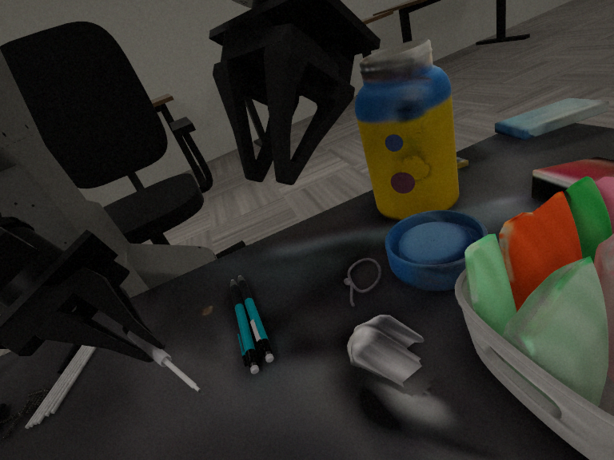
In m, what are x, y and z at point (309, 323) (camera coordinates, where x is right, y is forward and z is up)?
(0.003, 0.308, -0.089)

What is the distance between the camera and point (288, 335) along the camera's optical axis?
11.99 inches

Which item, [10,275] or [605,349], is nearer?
[605,349]

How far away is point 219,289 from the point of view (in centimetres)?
40.0

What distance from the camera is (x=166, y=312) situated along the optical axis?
39.5 centimetres

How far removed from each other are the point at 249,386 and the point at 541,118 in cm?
53.0

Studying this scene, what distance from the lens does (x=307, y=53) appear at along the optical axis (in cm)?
18.5

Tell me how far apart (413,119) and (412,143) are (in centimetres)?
2.4

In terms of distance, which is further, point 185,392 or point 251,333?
point 251,333

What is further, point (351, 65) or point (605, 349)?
point (351, 65)

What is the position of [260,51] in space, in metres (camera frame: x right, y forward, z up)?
(-0.028, 0.194, 0.107)

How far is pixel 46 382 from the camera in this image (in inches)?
14.02

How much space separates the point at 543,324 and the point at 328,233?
0.940 feet

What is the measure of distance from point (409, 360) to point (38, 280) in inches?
11.17

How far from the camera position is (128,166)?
4.447ft

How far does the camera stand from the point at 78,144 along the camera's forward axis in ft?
4.192

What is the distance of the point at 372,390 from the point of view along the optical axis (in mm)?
237
